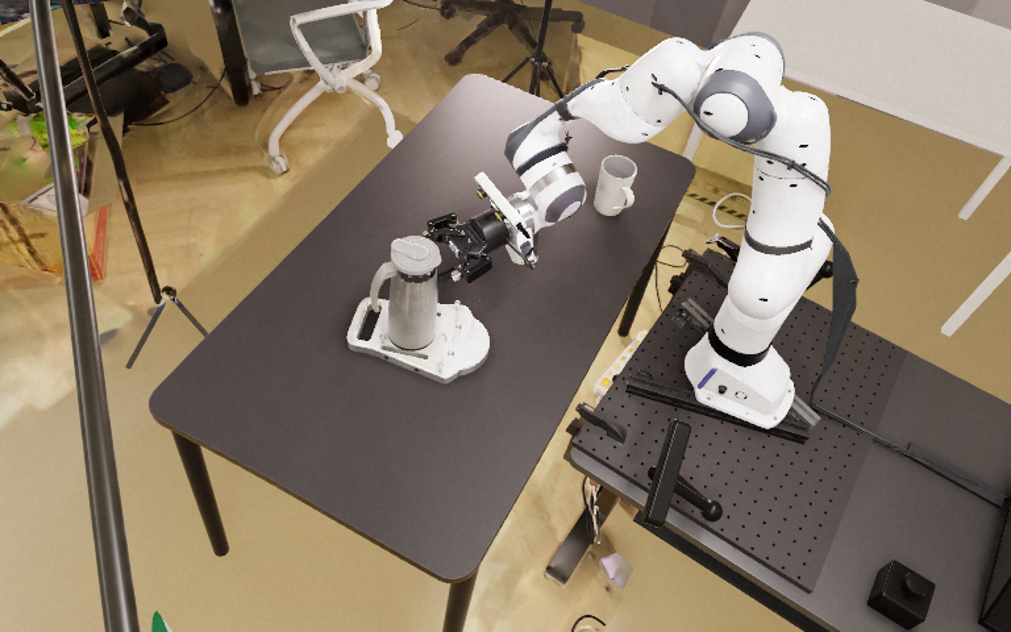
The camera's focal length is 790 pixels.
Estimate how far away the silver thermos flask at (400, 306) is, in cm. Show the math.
Real span ≈ 12.0 cm
Edge pixels: (372, 306), (437, 306)
Span in pixels = 437 − 372 = 65 px
Depth = focal length × real span ÷ span in pixels = 790 × 12.0 ÷ 65 = 145.8 cm
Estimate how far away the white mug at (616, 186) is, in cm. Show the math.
Real span ≈ 14.3 cm
Edge pixels: (611, 215), (622, 155)
Span in pixels = √((622 − 611)² + (215 − 155)²) = 61 px
Depth = focal length × real span ÷ span in pixels = 790 × 14.3 ÷ 61 = 185.2 cm
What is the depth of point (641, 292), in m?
2.421
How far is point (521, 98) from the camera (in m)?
2.167
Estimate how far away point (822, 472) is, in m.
1.535
